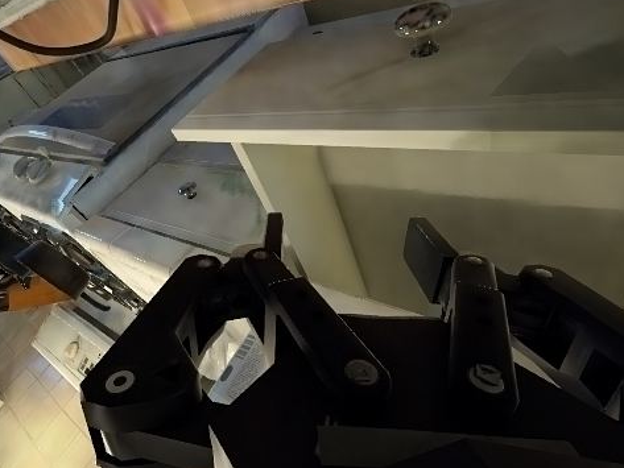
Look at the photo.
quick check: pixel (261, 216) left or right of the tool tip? left
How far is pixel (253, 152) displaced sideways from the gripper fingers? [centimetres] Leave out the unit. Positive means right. -5.5
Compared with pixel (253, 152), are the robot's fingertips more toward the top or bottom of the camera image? Bottom
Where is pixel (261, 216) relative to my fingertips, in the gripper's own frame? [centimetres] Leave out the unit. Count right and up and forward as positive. [-5.5, -11.8, 27.1]
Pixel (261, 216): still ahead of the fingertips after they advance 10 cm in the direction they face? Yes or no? Yes
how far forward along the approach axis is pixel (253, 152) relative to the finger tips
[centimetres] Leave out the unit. 16.1
